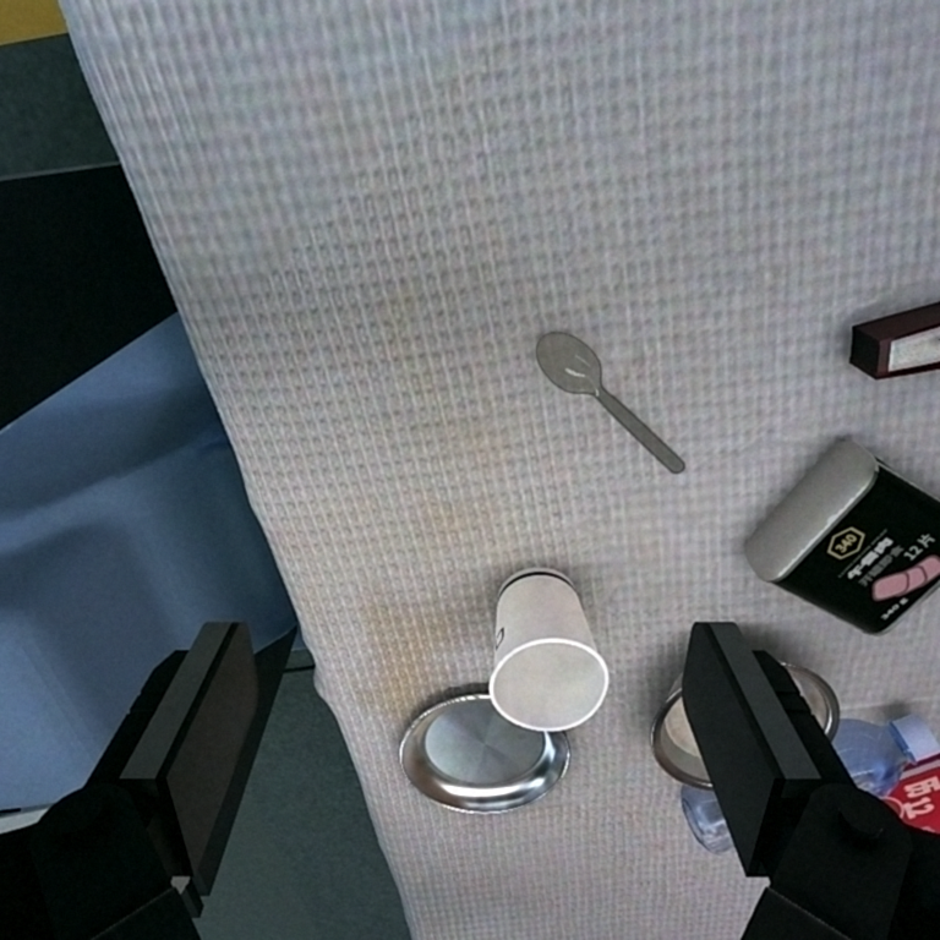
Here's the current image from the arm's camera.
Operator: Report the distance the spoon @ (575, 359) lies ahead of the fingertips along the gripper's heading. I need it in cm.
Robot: 28.2 centimetres
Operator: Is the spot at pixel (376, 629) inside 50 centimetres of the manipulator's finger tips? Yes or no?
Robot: yes
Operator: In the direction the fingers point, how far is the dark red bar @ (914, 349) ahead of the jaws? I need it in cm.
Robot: 25.5 centimetres
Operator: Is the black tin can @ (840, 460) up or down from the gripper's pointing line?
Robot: down
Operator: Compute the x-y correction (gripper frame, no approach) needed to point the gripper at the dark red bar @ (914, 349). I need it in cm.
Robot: 24.6 centimetres to the right, 1.4 centimetres down
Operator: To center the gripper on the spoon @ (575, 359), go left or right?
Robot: right
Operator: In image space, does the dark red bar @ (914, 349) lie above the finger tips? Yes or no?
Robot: yes
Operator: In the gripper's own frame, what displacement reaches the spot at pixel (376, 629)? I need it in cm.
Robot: 7.0 centimetres to the left, 23.7 centimetres down, 28.8 centimetres forward
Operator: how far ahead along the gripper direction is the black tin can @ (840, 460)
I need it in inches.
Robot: 10.6 inches
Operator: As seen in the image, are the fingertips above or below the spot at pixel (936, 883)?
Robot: above
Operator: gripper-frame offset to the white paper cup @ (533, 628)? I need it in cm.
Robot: 3.8 centimetres to the right, 17.7 centimetres down, 21.7 centimetres forward
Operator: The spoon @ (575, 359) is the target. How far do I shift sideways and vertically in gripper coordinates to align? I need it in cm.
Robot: 6.3 centimetres to the right, 2.7 centimetres down
